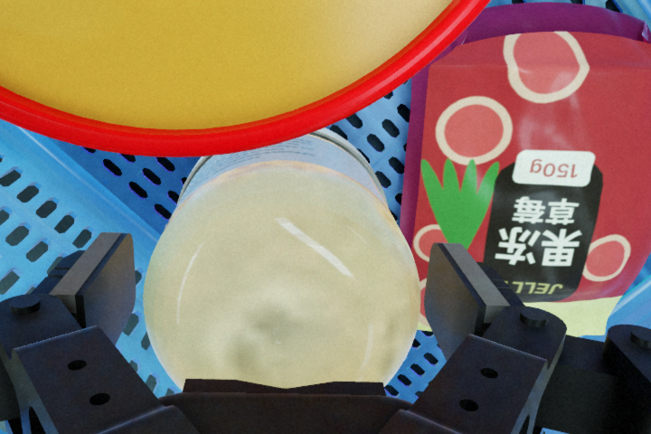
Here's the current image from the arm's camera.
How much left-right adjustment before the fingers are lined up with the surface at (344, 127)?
0.9 inches to the right

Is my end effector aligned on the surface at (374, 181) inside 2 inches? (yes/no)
yes

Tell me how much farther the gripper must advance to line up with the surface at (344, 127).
approximately 2.4 inches

